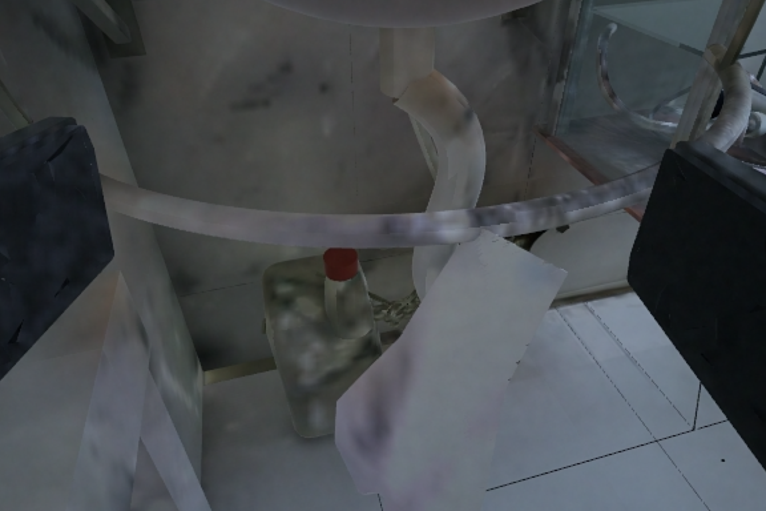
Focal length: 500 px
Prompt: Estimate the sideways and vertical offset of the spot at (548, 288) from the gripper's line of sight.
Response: Right by 7.7 centimetres / down by 9.9 centimetres.

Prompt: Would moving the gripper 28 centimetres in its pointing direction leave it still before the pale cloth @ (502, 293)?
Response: Nope.

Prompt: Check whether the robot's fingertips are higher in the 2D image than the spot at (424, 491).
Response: Yep.

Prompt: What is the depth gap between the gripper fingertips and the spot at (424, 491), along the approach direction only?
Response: 16.4 centimetres.

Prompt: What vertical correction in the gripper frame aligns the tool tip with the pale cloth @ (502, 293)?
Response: Down by 10.9 centimetres.

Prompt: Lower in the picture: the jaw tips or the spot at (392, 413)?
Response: The spot at (392, 413).

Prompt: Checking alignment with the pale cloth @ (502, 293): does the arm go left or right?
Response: Right.

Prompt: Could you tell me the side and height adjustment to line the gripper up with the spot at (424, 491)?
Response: Right by 3.4 centimetres / down by 31.4 centimetres.

